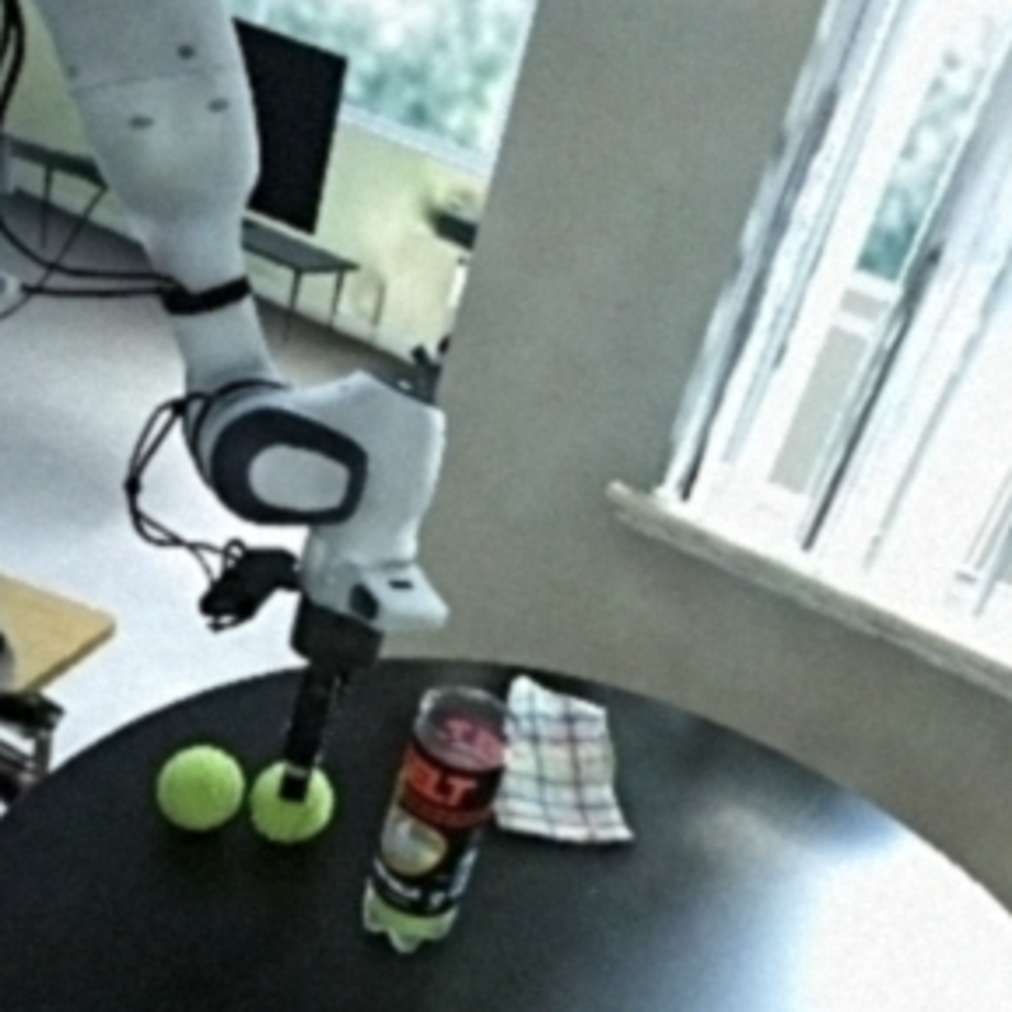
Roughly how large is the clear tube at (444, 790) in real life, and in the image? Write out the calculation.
Real size ≈ 20.9 cm
Endpoints: (392, 938), (480, 689)
Size in the image = √((480 - 392)² + (938 - 689)²) = 264 px
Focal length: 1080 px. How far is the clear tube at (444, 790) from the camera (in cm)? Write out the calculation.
Distance from the camera = focal length · real size / size in the image = 1080 · 20.9 / 264 = 85.5 cm
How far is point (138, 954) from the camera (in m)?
0.793
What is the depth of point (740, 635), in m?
1.613
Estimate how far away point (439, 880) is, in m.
0.831
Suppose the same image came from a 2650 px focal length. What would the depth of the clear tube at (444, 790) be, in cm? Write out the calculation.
Distance from the camera = focal length · real size / size in the image = 2650 · 20.9 / 264 = 209.8 cm
